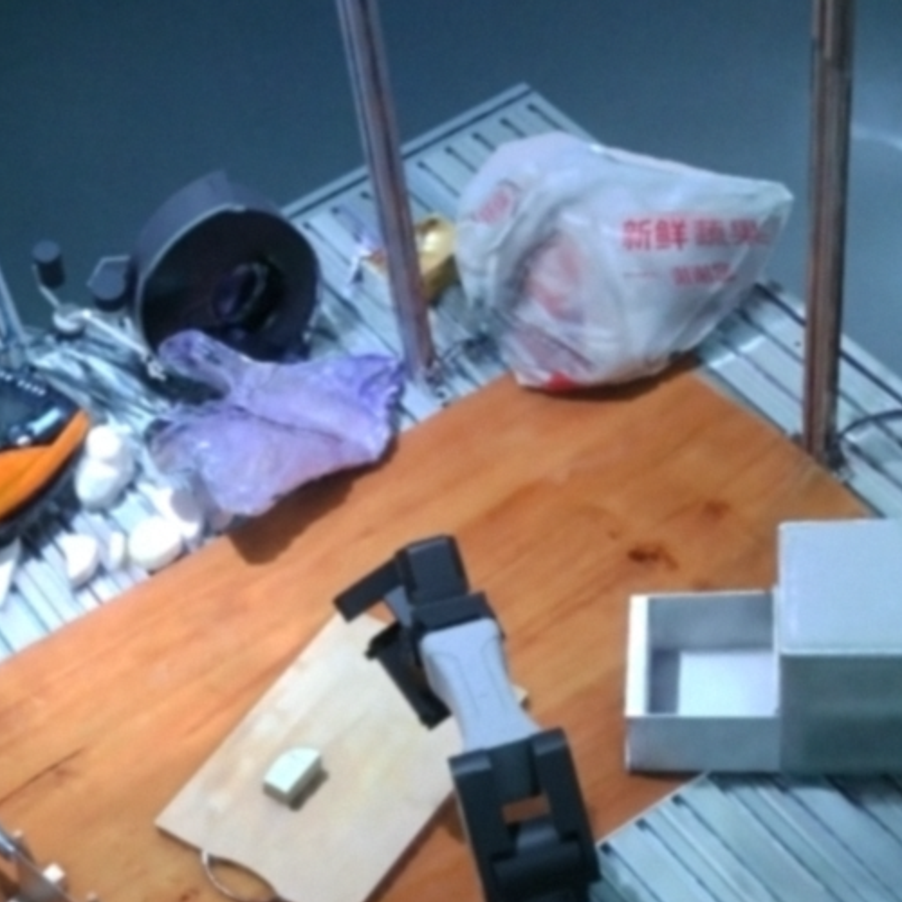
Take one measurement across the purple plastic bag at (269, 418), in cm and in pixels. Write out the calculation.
Physical size ≈ 17.6 cm
Edge pixels: (257, 515), (277, 362)
Size in the image = √((277 - 257)² + (515 - 362)²) = 154 px
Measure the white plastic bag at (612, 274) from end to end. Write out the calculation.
Physical size ≈ 34.7 cm
Edge pixels: (454, 237), (737, 304)
Size in the image = √((737 - 454)² + (304 - 237)²) = 291 px
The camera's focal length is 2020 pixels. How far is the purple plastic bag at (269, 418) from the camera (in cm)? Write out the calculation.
Depth = focal length × physical size / size in the image = 2020 × 17.6 / 154 = 230.9 cm
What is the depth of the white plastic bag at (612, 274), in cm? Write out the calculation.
Depth = focal length × physical size / size in the image = 2020 × 34.7 / 291 = 240.9 cm
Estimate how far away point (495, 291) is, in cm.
239.4
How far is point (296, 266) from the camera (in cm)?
234.7
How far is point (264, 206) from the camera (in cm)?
227.0
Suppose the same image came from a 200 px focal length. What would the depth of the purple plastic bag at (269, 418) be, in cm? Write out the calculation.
Depth = focal length × physical size / size in the image = 200 × 17.6 / 154 = 22.9 cm
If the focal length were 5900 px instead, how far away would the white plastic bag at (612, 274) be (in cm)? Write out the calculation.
Depth = focal length × physical size / size in the image = 5900 × 34.7 / 291 = 703.5 cm
